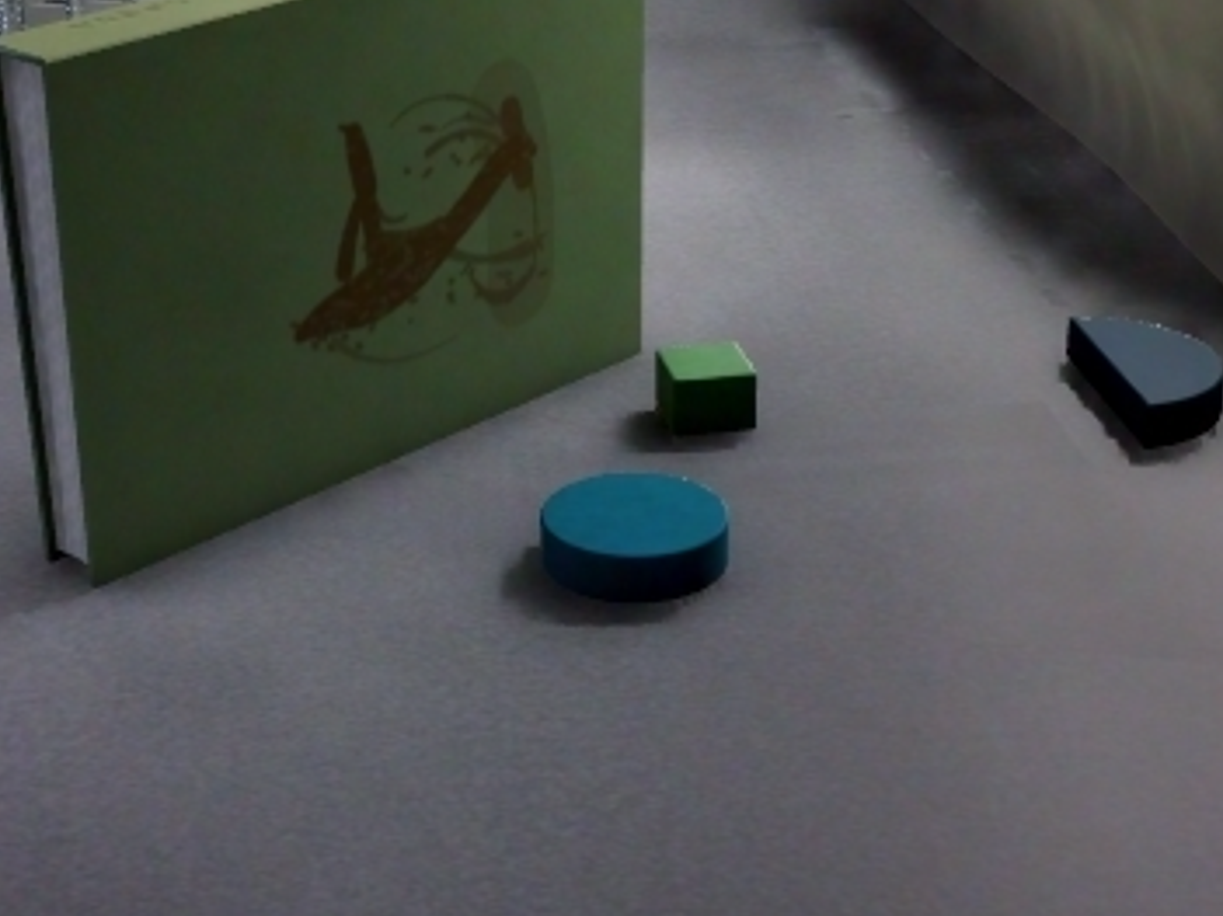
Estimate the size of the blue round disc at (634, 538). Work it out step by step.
True size ≈ 5.2 cm
Edge pixels: (540, 538), (728, 538)
Apparent size = 728 − 540 = 188 px
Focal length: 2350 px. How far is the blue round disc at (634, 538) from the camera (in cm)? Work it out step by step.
Depth = focal length × true size ÷ apparent size = 2350 × 5.2 ÷ 188 = 65.0 cm
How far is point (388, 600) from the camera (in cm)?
65.8
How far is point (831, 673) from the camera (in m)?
0.611
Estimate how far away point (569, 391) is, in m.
0.785
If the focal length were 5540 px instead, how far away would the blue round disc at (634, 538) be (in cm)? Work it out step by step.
Depth = focal length × true size ÷ apparent size = 5540 × 5.2 ÷ 188 = 153.2 cm
